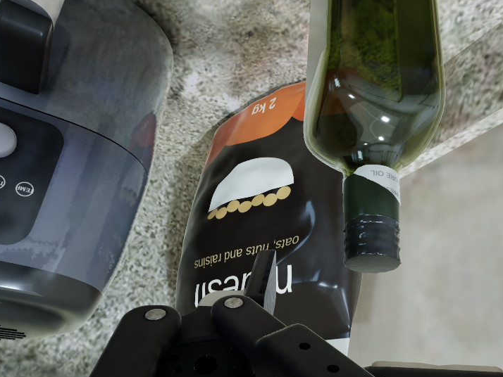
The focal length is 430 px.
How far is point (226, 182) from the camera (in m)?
0.51
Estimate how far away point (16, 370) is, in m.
0.49
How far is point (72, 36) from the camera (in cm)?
37.3
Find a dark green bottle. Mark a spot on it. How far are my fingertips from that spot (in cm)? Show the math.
Where the fingertips would meet: at (389, 263), depth ≈ 17.1 cm
Dark green bottle: at (382, 100), depth ≈ 22.7 cm
Forward = object depth − fingertip depth = 22.7 − 17.1 = 5.6 cm
Right of the fingertips ≈ 0.6 cm
Down from the fingertips ≈ -8.3 cm
Straight-line distance = √(forward² + right² + down²) = √(5.6² + 0.6² + (-8.3)²) = 10.0 cm
